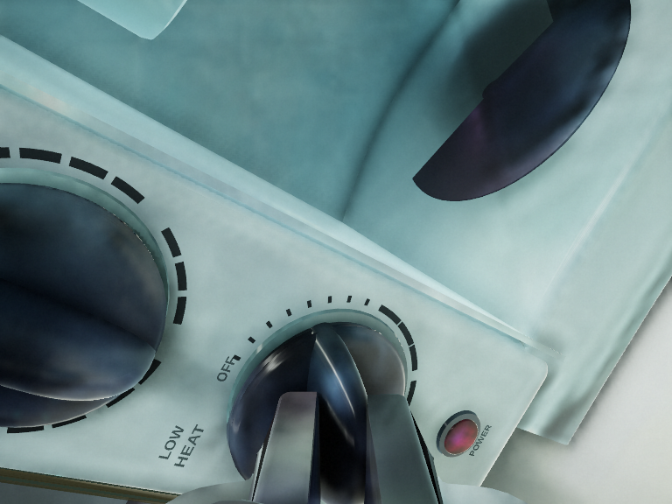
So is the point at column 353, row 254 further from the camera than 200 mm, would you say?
No

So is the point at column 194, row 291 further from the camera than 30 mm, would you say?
Yes

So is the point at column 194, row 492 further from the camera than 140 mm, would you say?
No

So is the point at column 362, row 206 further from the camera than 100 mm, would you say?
Yes

